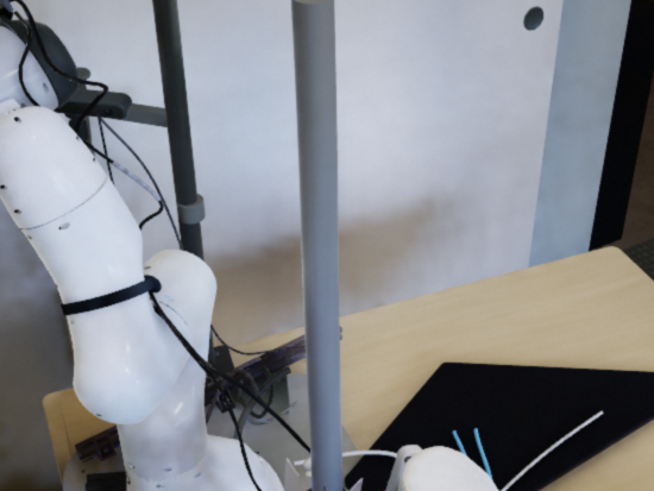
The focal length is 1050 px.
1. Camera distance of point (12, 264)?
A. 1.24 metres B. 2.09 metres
B. 2.09 metres
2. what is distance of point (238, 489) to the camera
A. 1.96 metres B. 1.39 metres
B. 1.39 metres
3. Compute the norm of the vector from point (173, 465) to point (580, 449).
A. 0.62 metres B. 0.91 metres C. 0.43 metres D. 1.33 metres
A. 0.62 metres
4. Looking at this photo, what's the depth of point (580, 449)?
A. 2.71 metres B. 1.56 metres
B. 1.56 metres
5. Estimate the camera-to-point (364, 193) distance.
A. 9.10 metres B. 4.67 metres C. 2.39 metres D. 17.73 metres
C. 2.39 metres
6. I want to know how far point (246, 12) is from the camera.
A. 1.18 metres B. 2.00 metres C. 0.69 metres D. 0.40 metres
B. 2.00 metres
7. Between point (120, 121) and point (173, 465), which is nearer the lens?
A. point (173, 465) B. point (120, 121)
A. point (173, 465)
